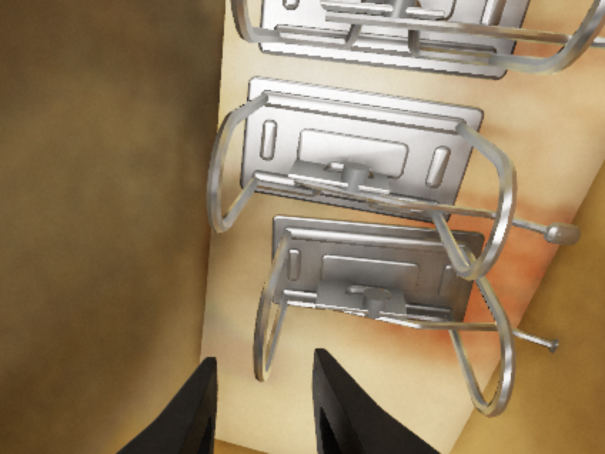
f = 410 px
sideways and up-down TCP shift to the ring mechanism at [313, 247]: Right 0.020 m, up 0.007 m
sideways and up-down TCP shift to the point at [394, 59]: Right 0.043 m, up 0.079 m
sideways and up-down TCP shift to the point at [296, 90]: Right 0.012 m, up 0.068 m
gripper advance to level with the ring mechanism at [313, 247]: 0.061 m
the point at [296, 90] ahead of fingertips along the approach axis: 0.063 m
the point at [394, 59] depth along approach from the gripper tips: 0.056 m
